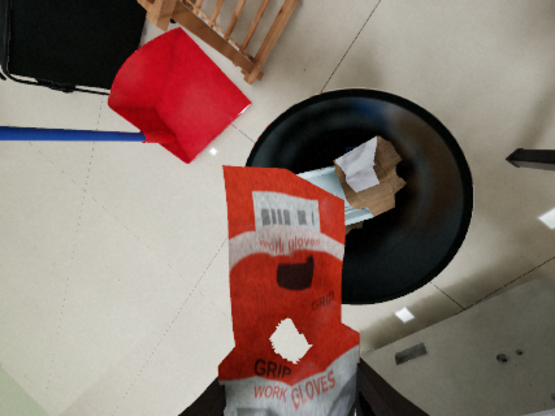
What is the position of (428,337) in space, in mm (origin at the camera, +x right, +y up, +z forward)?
(341, -289, 429)

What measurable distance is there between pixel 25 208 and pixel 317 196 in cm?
160.3

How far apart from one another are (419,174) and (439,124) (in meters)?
0.129

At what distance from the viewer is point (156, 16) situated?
0.246 m

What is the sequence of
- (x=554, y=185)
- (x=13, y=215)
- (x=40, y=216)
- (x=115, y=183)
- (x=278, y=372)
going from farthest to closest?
(x=13, y=215), (x=40, y=216), (x=115, y=183), (x=554, y=185), (x=278, y=372)

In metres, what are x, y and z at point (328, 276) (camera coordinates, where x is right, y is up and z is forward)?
(0.024, -0.031, 0.091)

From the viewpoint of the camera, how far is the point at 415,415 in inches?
2.30

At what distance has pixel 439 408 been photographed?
32.4 cm

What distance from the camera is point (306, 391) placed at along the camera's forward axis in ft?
0.301

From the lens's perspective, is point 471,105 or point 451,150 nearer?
point 451,150

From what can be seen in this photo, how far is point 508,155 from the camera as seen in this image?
363 mm

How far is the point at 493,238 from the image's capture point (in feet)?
1.338

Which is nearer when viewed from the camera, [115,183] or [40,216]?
[115,183]

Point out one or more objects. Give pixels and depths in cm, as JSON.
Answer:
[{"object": "red dustpan", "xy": [148, 83], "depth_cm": 57.1}, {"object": "wooden rack", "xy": [164, 14], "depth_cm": 25.4}, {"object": "torn cardboard", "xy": [365, 165], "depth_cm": 33.5}]

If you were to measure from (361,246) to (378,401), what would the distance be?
1.076 ft

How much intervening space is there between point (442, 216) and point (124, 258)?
110.7 cm

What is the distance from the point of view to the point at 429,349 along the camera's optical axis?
408 mm

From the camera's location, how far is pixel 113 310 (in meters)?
1.070
